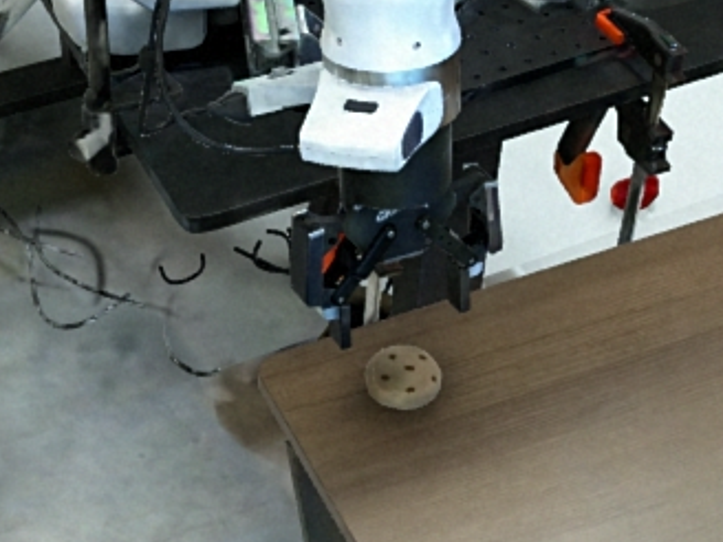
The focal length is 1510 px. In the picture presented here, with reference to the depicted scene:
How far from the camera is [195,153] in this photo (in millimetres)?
1164

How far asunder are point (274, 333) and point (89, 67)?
959mm

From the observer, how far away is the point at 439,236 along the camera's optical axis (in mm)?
1016

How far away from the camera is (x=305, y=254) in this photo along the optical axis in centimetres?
98.4

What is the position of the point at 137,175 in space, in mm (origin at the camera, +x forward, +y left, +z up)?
(2300, 342, 146)

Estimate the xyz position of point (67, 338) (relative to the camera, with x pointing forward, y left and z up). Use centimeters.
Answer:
(205.6, 40.2, -9.2)

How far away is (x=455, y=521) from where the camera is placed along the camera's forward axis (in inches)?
39.76

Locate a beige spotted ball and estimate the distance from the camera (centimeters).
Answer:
(393, 377), 105.3 centimeters

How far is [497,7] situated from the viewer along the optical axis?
1.304 meters

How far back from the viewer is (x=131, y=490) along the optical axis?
188.2cm

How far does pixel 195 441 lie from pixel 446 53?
111.3cm

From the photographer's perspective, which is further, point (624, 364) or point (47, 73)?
point (47, 73)

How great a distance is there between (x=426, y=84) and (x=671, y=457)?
33.6 cm

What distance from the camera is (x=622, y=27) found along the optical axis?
1272 mm

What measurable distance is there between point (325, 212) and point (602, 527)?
391 mm

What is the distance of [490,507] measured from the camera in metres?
1.020

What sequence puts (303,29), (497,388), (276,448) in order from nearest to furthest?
(497,388)
(303,29)
(276,448)

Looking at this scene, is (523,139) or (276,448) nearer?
(276,448)
